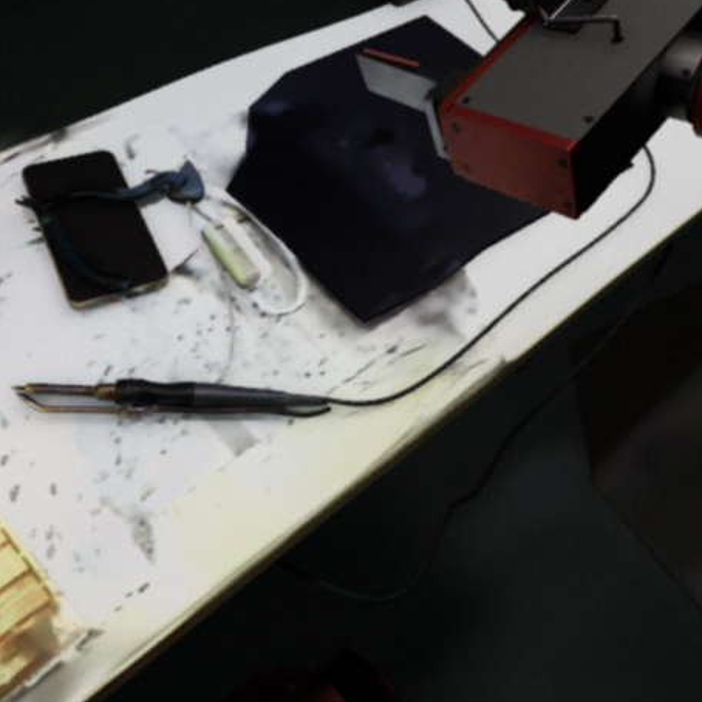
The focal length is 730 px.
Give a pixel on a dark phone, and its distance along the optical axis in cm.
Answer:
[109, 223], 59.8 cm

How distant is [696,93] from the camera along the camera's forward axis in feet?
1.06

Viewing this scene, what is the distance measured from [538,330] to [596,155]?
308 mm

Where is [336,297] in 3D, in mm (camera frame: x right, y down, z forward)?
(-12, -44, 602)

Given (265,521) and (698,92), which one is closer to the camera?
(698,92)

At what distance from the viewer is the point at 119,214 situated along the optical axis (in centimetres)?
60.6

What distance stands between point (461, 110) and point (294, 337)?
275 mm

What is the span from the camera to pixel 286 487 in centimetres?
50.4

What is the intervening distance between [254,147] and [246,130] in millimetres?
32

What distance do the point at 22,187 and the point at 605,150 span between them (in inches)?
19.55

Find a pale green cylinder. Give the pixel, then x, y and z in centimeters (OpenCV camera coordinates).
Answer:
(235,262), at (-9.2, -7.1, 58.3)

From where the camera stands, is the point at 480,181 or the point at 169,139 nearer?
the point at 480,181

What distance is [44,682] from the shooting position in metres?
0.42

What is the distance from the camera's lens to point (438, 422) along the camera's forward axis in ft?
1.82

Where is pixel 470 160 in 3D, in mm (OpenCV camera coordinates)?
(58, -93, 356)

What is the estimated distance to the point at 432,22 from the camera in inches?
33.21

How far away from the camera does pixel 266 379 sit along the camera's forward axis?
55.0 cm

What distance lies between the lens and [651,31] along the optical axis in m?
0.33

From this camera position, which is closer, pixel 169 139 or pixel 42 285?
pixel 42 285
